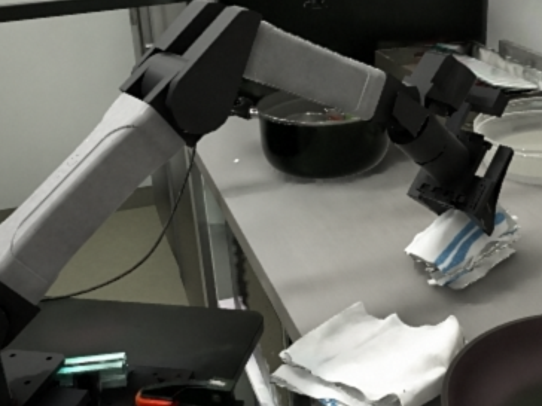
[request] what is distance of pixel column 514, row 250 to the camera
[reply] 109.9 cm
[request] What's the range from the camera to pixel column 216, row 104?
[reply] 73.0 cm
[request] Depth difference? pixel column 480, row 156 vs. pixel column 493, row 385.
[reply] 15.3 cm
